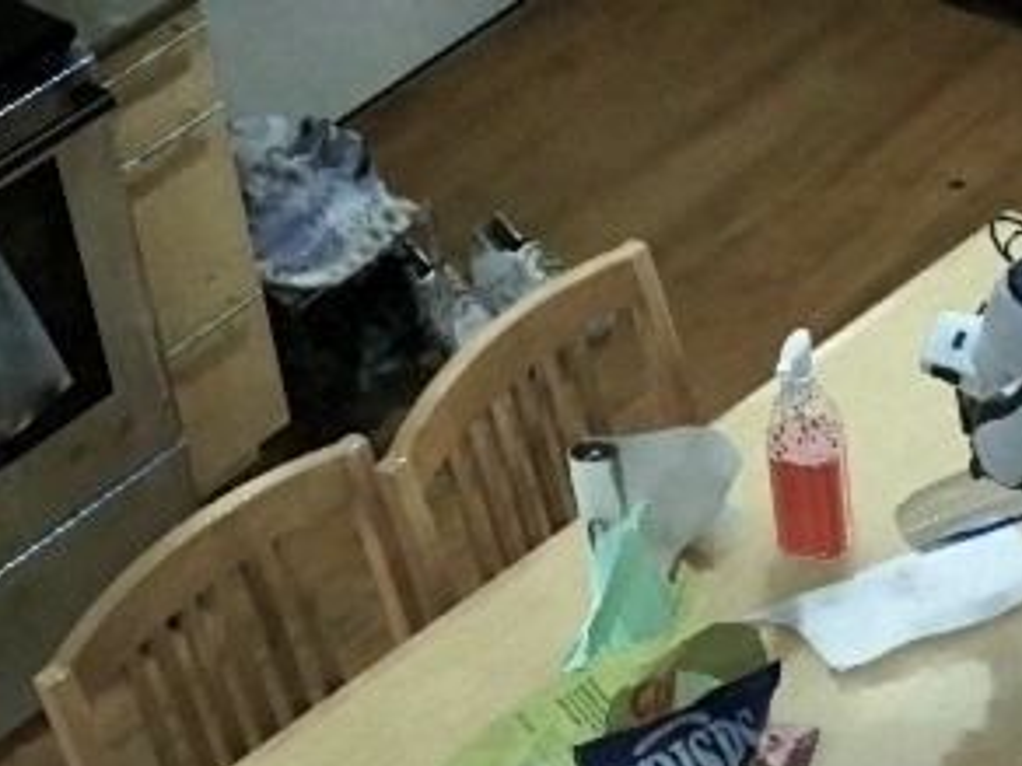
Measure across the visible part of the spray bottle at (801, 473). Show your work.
Actual size ~ 8.1 cm
Endpoints: (770, 477), (850, 469)
Apparent size = sqrt((850 - 770)**2 + (477 - 469)**2) = 80 px
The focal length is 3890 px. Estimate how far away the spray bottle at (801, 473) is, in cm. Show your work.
Depth = focal length * actual size / apparent size = 3890 * 8.1 / 80 = 393.9 cm
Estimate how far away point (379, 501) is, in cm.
404.7
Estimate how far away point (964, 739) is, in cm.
372.3
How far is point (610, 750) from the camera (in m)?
3.35
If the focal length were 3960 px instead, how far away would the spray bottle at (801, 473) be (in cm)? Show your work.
Depth = focal length * actual size / apparent size = 3960 * 8.1 / 80 = 400.9 cm
